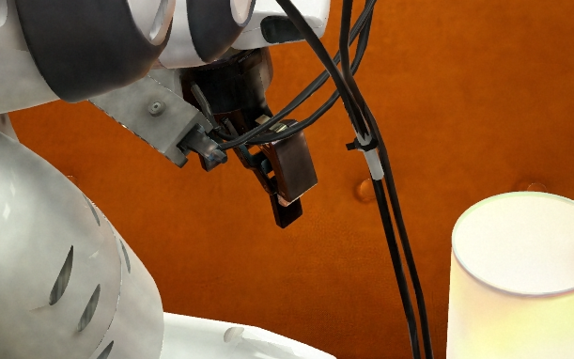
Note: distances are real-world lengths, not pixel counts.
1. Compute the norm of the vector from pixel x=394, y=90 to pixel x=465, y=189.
0.13 metres
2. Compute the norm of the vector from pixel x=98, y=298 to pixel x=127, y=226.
1.18 metres
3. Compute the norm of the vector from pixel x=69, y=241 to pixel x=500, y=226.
0.92 metres
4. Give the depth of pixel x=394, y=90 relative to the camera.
1.82 metres
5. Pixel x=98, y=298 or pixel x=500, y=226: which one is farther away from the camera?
pixel x=500, y=226
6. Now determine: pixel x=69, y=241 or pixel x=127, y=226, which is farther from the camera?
pixel x=127, y=226
